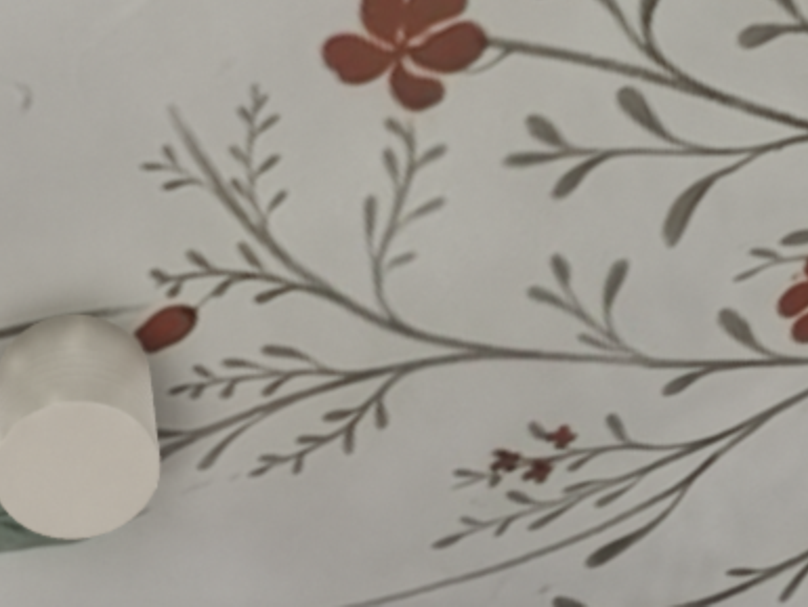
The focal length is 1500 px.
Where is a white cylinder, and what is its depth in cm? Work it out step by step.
Location: (72, 391)
Edges: (75, 315), (75, 539)
Size in the image = 539 - 315 = 224 px
Physical size: about 2.8 cm
Depth = focal length * physical size / size in the image = 1500 * 2.8 / 224 = 18.8 cm
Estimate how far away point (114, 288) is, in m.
0.190
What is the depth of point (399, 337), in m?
0.200
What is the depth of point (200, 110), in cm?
18.2
